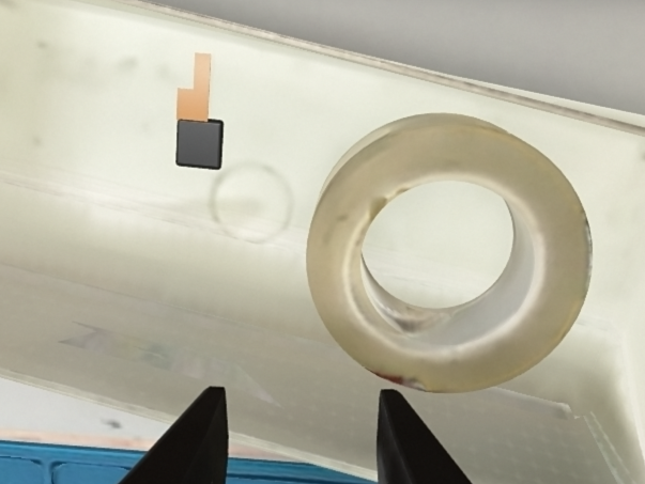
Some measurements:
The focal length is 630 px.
Between the point at (395, 474) and the point at (578, 251), how much farther out is the latter? Use cm. -> About 5.0 cm further away.
checking depth order, the point at (100, 462) or the point at (294, 378) nearer the camera? -> The closer one is the point at (294, 378).
How much distance separates the camera from the clear tape roll located at (371, 322)? Use cm. -> About 14.6 cm.
How far away does the point at (122, 222) sit from the point where this was shot? Use cm. -> 16.5 cm or so.
The clear tape roll located at (371, 322) and the point at (578, 251): distance? Use cm. -> Roughly 4.8 cm in a straight line.
please estimate depth for the point at (551, 359)
Use cm. -> The depth is 16.9 cm.
Tell me how far into the scene the point at (28, 157) sits, measured from the camera. Use cm. -> It's about 16.2 cm away.
